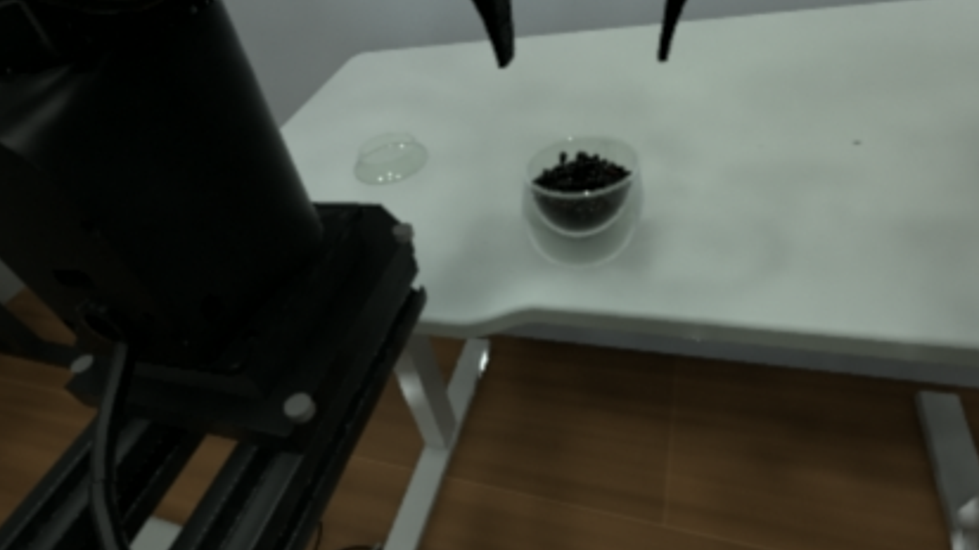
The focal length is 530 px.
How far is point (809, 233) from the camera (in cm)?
41.3
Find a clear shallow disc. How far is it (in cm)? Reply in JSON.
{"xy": [389, 164], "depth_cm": 58.2}
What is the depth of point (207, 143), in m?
0.15
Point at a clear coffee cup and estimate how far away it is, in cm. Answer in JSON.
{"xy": [596, 228], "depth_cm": 39.3}
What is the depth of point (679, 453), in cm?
110.2
